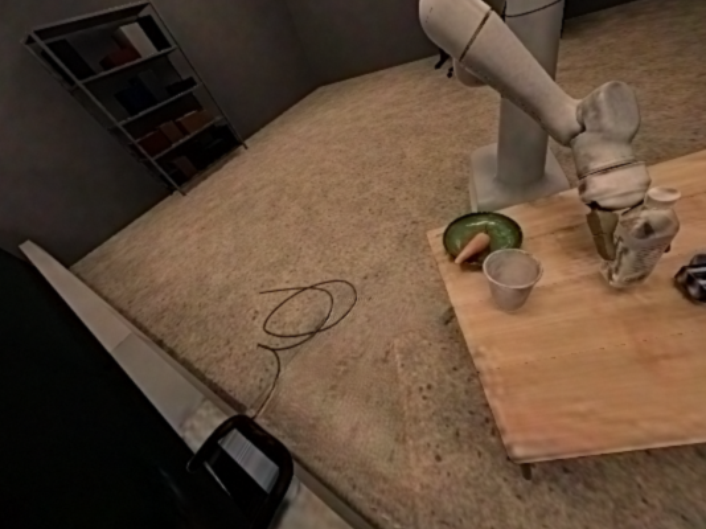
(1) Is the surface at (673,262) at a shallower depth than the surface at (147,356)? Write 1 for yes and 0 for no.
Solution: 1
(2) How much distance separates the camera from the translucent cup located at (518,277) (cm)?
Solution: 56.4cm
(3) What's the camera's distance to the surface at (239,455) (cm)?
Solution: 56.9cm
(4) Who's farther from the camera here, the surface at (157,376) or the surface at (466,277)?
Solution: the surface at (157,376)
